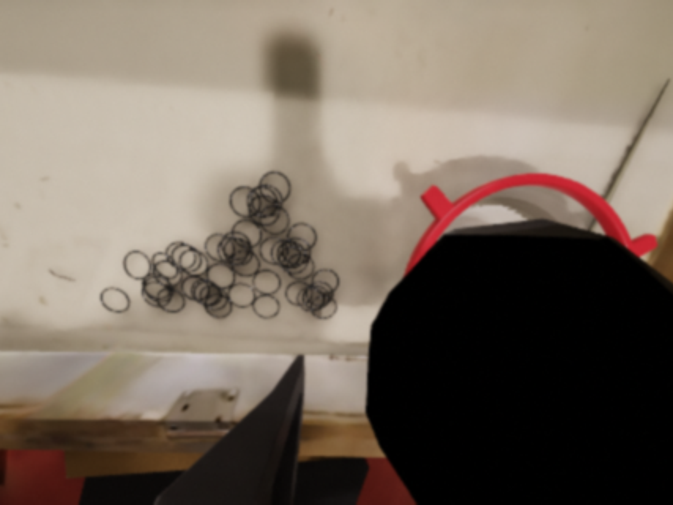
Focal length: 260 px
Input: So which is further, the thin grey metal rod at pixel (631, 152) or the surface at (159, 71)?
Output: thin grey metal rod at pixel (631, 152)
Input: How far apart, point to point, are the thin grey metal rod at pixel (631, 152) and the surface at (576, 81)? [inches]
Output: 2.2
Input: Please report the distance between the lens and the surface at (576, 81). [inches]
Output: 6.0
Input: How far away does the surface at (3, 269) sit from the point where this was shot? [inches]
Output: 6.5
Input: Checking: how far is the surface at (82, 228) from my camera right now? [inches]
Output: 6.3
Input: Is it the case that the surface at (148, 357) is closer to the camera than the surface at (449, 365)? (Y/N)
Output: N
